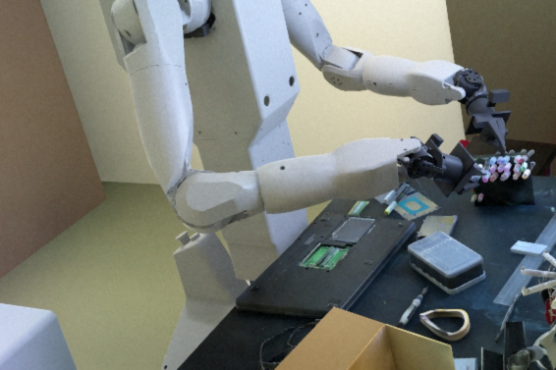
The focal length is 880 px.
- How much jaw opening does the lidded parts box at [454, 278] require in m?
- 0.11 m
- Work out how far the black laptop at [317, 276] is from the lidded parts box at [454, 278]. I need it in m.
- It comes to 0.31 m.
- The flat rectangular plate at [419, 207] — depth in m?
- Close to 2.15 m.
